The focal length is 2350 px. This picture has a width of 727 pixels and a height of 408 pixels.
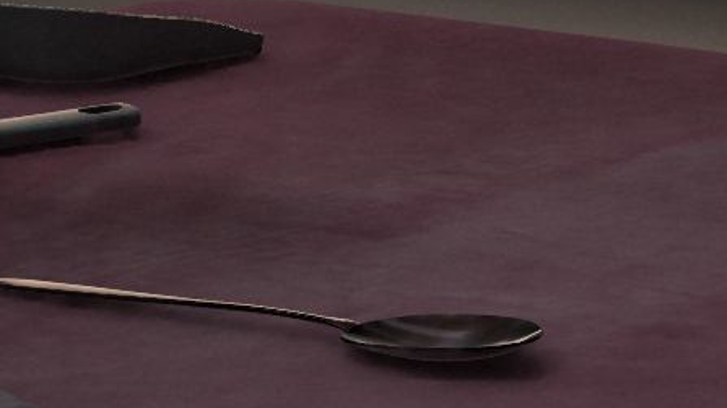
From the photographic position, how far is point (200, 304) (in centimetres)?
63.6

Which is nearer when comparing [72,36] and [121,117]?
[121,117]

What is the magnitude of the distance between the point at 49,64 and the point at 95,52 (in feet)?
0.064

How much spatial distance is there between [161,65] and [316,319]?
1.313 feet

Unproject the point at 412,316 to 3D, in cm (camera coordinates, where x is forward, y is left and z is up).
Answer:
(62.6, -1.3, -3.0)

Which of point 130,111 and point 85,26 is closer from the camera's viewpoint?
point 130,111

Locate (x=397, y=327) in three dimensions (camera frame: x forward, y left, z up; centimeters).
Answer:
(62.3, -0.9, -3.3)

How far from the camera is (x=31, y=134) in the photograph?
0.851 metres

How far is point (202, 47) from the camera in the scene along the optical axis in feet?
3.340

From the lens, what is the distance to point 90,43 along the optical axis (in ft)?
3.169

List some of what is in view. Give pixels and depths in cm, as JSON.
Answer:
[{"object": "metal spoon", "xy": [386, 334], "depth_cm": 62.0}]

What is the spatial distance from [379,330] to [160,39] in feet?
1.299

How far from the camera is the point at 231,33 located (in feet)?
3.374

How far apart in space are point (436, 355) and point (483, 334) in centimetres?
2.7

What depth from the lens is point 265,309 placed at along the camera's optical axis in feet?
2.063

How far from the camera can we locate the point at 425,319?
0.625 meters

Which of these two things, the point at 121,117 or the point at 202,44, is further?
the point at 202,44

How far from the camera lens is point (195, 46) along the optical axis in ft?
3.327
